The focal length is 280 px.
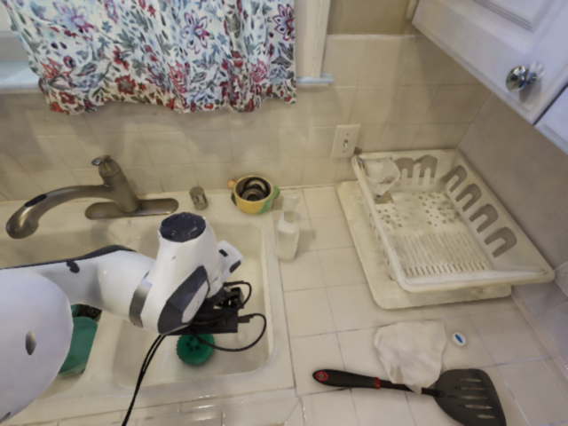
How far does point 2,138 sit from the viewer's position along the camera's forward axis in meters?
0.692

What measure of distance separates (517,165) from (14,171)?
4.326 feet

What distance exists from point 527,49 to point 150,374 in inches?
39.50

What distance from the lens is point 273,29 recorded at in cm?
56.1

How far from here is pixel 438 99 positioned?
0.762m

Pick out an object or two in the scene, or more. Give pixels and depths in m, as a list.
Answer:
- white soap bottle [287,244]: 0.703 m
- yellow bowl [235,185]: 0.845 m
- faucet [111,187]: 0.737 m
- spatula [456,412]: 0.548 m
- white dish rack [431,241]: 0.791 m
- crumpled white paper towel [420,346]: 0.628 m

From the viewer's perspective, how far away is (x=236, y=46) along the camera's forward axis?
52.2 centimetres

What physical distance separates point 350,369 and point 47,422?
0.590m

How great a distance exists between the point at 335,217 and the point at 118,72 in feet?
2.145

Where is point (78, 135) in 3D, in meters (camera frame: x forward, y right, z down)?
(0.711, -0.518, -0.196)

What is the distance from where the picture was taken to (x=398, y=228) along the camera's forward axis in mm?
816

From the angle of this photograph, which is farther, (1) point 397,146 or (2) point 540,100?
(1) point 397,146

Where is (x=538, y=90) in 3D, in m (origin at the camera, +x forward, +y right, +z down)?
(0.351, 0.316, -0.153)

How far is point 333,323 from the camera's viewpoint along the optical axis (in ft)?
2.179

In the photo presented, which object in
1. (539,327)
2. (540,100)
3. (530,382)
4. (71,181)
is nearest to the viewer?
(540,100)

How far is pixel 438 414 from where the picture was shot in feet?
1.835

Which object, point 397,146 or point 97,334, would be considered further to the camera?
point 397,146

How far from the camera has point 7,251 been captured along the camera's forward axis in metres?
0.817
